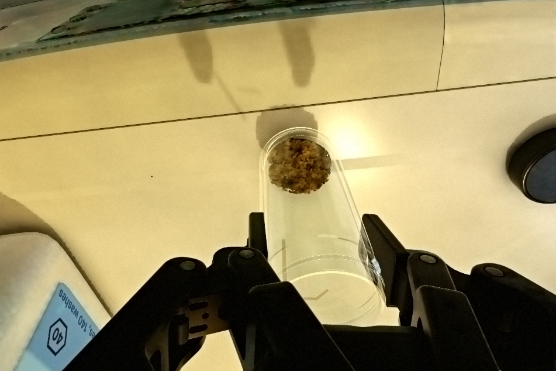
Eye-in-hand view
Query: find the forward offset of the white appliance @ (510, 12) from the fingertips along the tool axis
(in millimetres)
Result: 42
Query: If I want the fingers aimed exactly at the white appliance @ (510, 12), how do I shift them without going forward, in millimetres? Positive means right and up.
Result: (107, 100)
